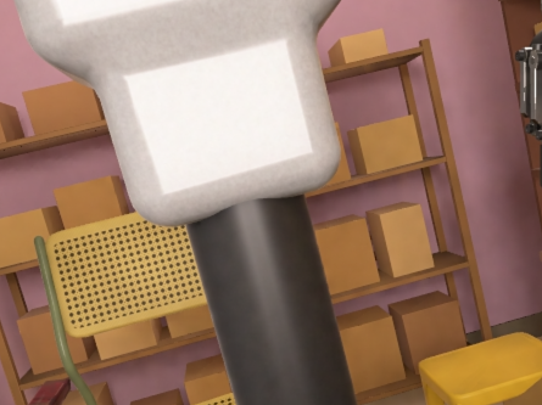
Input: Need depth of point column 154, row 56 from the camera. In cm, please.
Output: roughly 64.1 cm
Input: Need depth of point column 72, row 335 from the camera. In cm, please.
Output: roughly 142.2 cm
Input: Need depth of point column 169, row 77 from the camera. In cm, please.
Output: roughly 64.7 cm
Input: Need depth of point column 62, row 264 from the camera. In cm, please.
Output: roughly 145.3 cm
Input: Need depth of point column 225, row 404 from the camera. In cm, please.
Output: roughly 141.6 cm
Input: Need depth of point column 175, row 10 from the camera. In cm, please.
Output: roughly 62.9 cm
